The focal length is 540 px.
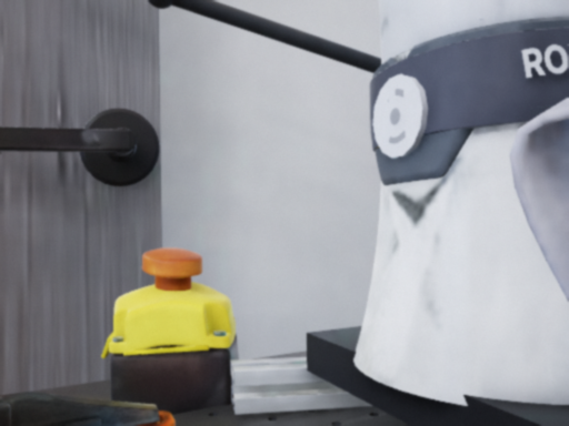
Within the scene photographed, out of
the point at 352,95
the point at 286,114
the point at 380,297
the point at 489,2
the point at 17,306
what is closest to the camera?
the point at 489,2

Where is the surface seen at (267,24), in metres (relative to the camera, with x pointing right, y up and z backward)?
(-0.018, 0.197, -0.563)

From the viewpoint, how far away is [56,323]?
1.971 feet

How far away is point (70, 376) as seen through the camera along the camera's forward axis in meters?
0.60

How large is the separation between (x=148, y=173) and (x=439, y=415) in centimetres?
49.5

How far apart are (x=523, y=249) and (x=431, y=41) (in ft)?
0.29

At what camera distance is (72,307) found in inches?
23.90

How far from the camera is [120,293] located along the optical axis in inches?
24.64

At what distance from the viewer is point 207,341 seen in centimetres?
32.7

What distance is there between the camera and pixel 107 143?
1.821ft

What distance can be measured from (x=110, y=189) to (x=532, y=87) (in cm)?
51.9

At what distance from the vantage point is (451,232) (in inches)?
8.25

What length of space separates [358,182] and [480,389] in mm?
811

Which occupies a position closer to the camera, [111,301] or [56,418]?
[56,418]

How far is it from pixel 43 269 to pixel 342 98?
23.54 inches

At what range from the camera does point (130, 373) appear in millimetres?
324

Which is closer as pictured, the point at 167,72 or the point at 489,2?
the point at 489,2

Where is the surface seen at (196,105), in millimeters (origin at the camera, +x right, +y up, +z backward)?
(-141, 171, -859)

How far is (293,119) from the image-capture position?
0.94 meters

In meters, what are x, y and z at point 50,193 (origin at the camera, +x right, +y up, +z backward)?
(-0.261, 0.022, -0.601)

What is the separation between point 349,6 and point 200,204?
46.3 cm

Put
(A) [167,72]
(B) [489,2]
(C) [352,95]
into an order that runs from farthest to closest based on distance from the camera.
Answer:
(C) [352,95] → (A) [167,72] → (B) [489,2]

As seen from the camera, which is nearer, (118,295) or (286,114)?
(118,295)
